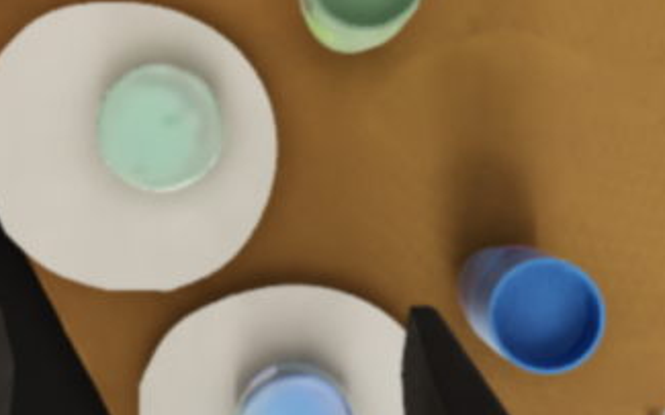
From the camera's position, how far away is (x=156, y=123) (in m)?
0.243

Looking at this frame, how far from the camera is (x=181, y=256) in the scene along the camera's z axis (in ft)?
0.829

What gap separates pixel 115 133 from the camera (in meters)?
0.242

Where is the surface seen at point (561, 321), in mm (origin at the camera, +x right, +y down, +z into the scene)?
(48, 24, 222)

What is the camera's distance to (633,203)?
26.2 centimetres

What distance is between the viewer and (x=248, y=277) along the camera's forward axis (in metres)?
0.258

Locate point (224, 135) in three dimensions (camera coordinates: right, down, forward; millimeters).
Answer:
(-27, -18, 252)

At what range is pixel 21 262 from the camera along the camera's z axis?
0.852 ft

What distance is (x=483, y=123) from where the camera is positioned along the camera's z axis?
26.0 centimetres

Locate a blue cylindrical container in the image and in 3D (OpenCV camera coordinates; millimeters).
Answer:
(541, 326), at (43, 24, 222)

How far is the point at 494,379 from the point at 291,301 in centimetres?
5.4

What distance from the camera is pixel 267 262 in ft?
0.847
